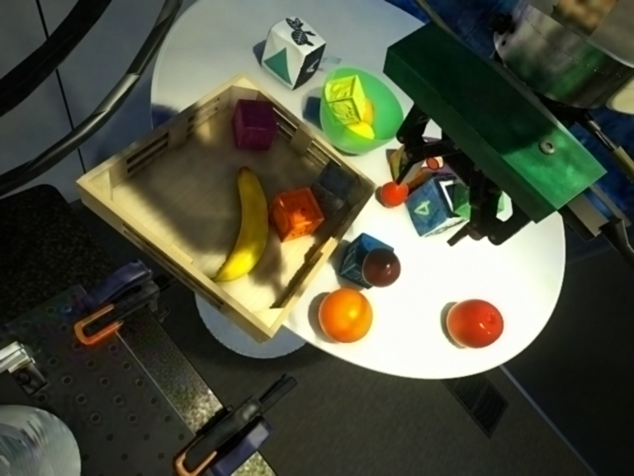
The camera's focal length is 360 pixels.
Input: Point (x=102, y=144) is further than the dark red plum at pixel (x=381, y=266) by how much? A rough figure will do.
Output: Roughly 84 cm
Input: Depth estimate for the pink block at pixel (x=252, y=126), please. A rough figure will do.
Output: Roughly 52 cm
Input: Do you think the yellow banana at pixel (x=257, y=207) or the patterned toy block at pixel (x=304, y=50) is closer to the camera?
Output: The yellow banana
